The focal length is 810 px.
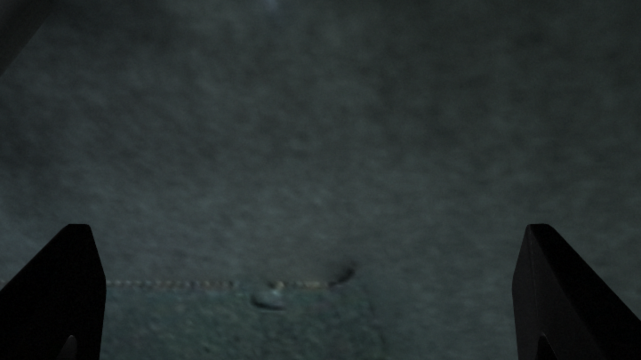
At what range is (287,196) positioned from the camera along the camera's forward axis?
970 millimetres

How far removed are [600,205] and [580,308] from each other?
829 millimetres

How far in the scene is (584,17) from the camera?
28.39 inches

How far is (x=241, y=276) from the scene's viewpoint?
1105 millimetres

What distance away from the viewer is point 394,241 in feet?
3.24

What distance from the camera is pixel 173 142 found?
948 mm

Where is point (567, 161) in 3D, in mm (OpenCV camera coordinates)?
(255, -19, 840)

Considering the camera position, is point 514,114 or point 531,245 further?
point 514,114

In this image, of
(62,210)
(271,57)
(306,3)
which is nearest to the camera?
(306,3)

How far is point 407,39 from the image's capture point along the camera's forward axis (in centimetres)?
77.8

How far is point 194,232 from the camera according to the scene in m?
1.06

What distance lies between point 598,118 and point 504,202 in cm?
15.2

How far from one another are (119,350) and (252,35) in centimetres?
70.6

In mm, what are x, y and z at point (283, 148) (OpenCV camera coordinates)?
(-42, -35, 917)

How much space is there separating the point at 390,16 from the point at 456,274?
0.38 metres

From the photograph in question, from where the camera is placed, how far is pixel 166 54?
0.86 meters

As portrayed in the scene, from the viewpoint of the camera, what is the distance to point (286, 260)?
3.469 ft

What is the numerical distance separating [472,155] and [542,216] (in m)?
0.12

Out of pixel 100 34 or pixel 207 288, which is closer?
pixel 100 34

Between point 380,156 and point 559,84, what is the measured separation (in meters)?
0.21

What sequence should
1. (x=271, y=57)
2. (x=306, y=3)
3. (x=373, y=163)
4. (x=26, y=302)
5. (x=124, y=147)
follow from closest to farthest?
(x=26, y=302)
(x=306, y=3)
(x=271, y=57)
(x=373, y=163)
(x=124, y=147)

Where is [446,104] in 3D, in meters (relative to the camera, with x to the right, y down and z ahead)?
(0.127, -0.076, 0.822)

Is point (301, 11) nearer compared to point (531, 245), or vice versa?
point (531, 245)
